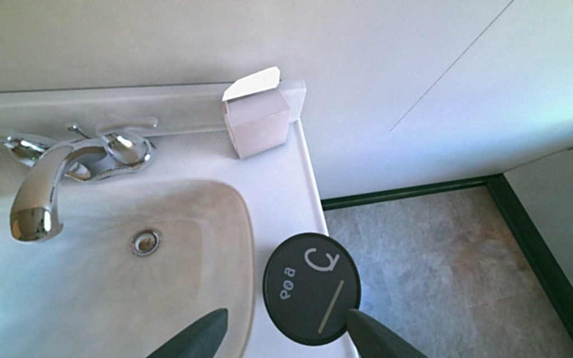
tool-frame move to the faucet at <75, 159> (inches) = left by 10.1, up by 5.2, forward by 3.4
tool-frame move to the cardboard box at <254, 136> (inches) = left by 1.8, up by 6.8, forward by 4.7
tool-frame move to the spot at pixel <286, 334> (inches) = left by 0.0, down by 0.5, forward by 0.3
tool-frame move to the spot at pixel <248, 13> (inches) = left by 1.6, up by 11.1, forward by 1.6
tool-frame move to the spot at pixel <337, 124> (inches) = right by 4.4, up by 10.1, forward by 10.4
